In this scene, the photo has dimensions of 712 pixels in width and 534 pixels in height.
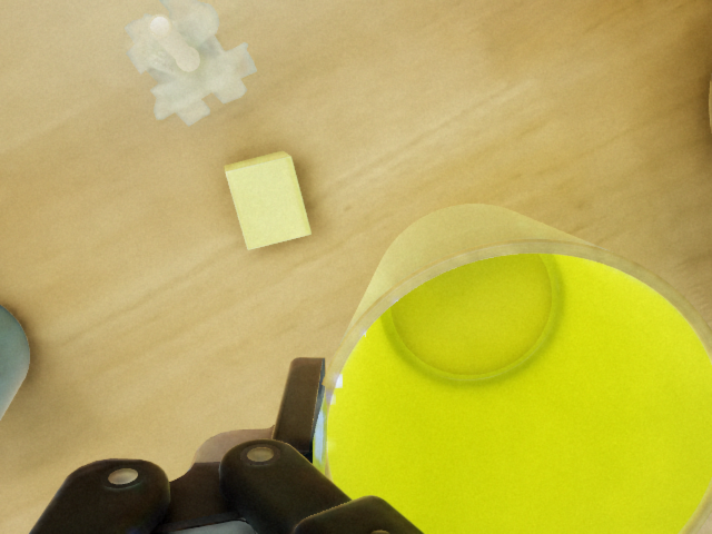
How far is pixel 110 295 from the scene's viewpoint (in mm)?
361

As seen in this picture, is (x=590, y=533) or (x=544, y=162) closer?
(x=590, y=533)

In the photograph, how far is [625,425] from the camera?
17.7cm

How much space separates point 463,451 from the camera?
199mm

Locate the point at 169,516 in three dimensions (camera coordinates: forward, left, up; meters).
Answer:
(0.107, 0.025, -0.034)

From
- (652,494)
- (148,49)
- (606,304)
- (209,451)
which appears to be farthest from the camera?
(148,49)

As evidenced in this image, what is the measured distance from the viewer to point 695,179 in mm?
348

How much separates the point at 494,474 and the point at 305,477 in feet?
0.316

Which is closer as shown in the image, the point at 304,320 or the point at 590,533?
the point at 590,533

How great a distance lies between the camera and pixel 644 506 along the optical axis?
0.160 metres

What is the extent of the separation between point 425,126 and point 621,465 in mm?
200

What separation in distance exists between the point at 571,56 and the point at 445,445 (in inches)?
7.94

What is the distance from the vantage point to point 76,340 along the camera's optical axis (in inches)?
14.46

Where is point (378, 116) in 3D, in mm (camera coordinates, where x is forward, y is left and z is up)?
(339, -10, 65)

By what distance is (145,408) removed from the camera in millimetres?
377

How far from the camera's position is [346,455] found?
0.160 metres

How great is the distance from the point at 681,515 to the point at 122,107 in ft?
0.898
